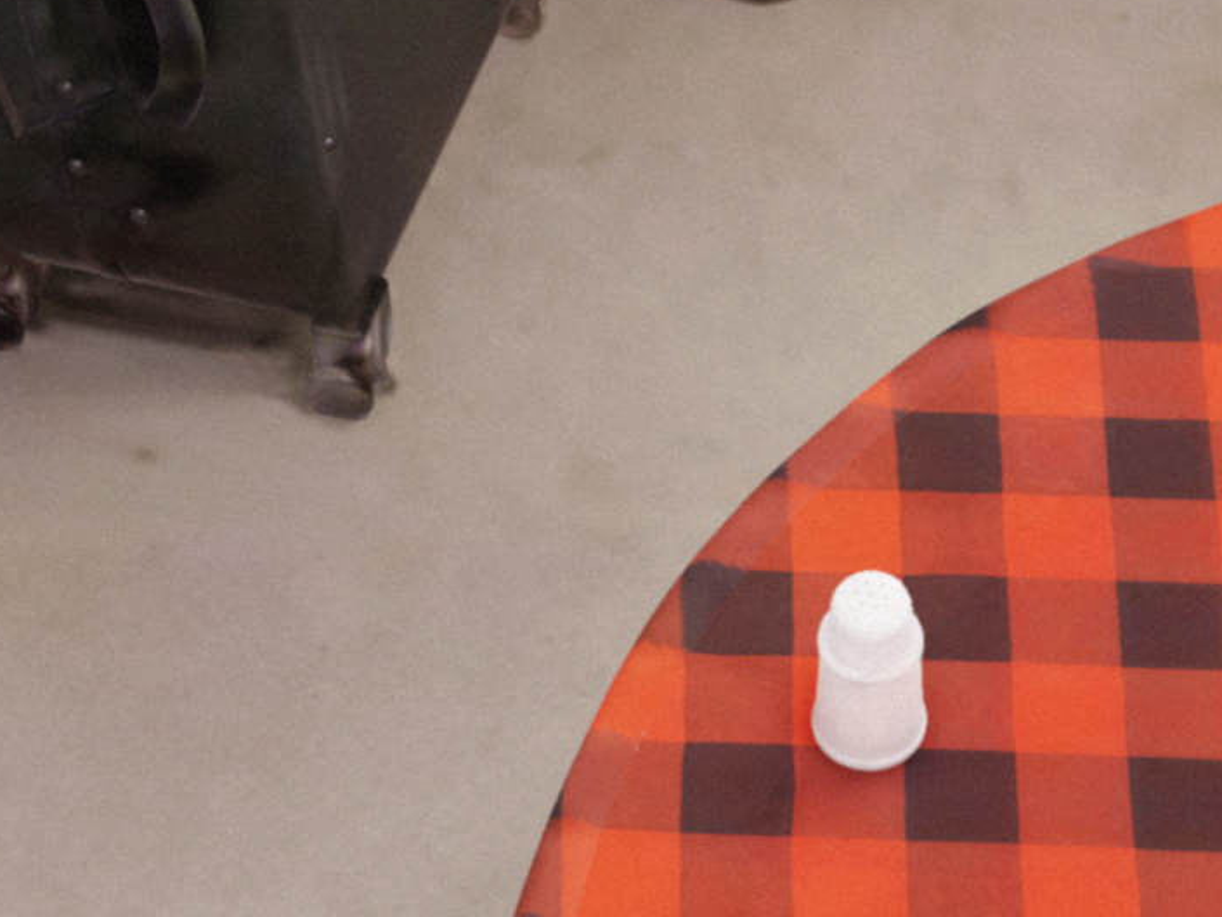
**Question:** Tell me the distance between the camera and the small white container at (x=855, y=706). Report lengths in feet. Return JSON.
**Answer:** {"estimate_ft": 4.3}

